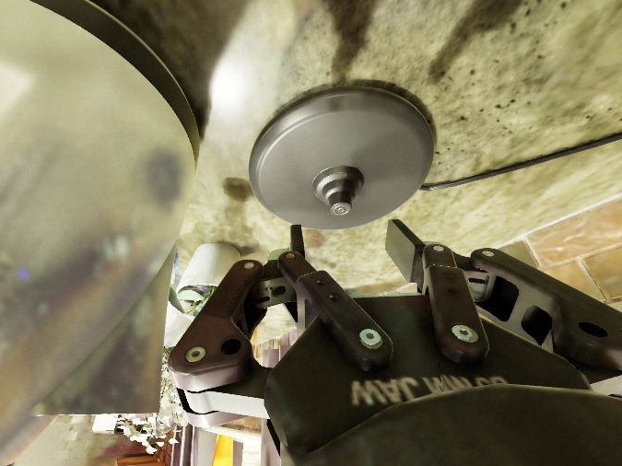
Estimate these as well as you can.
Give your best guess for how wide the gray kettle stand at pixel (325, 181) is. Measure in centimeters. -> 14.9 centimeters
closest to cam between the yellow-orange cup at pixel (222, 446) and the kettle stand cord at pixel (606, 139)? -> The kettle stand cord
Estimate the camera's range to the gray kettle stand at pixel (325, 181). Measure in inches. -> 8.9 inches
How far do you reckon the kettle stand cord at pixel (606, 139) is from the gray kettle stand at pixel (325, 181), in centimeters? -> 22.4 centimeters
